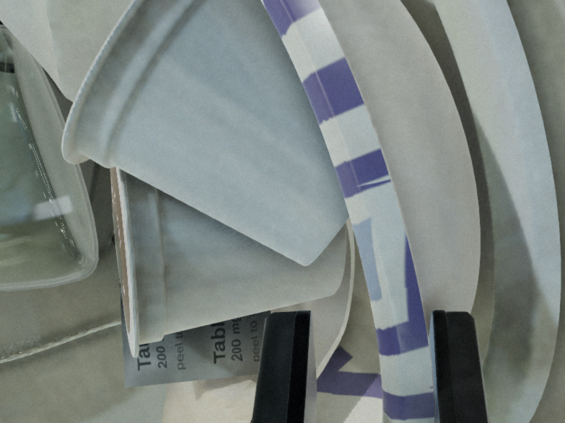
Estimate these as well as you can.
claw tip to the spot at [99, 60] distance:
61 millimetres
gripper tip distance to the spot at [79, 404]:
395 millimetres
